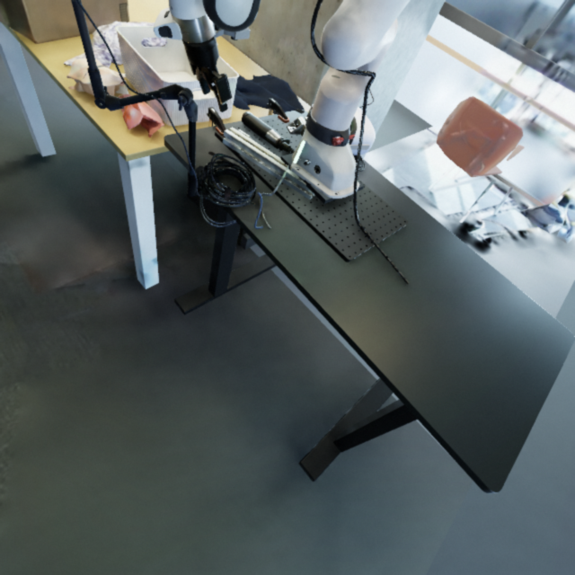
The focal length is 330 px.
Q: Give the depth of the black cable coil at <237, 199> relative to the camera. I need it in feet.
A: 3 feet
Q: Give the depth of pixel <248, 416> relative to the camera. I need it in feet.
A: 5 feet
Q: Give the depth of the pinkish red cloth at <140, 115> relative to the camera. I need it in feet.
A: 3 feet
